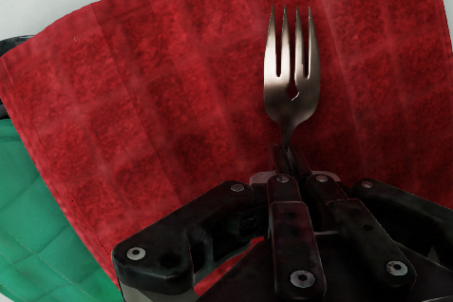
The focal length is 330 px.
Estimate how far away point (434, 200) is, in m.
0.199
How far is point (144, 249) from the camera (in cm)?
8.4
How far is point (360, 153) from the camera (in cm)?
18.4
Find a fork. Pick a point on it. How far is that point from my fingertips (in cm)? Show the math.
Where the fingertips would meet: at (281, 161), depth ≈ 17.1 cm
Fork: at (306, 103), depth ≈ 14.6 cm
Ahead = object depth - fingertip depth = 14.6 - 17.1 = -2.5 cm
Right of the fingertips ≈ 0.8 cm
Down from the fingertips ≈ -2.9 cm
Distance = √(ahead² + right² + down²) = √((-2.5)² + 0.8² + (-2.9)²) = 3.9 cm
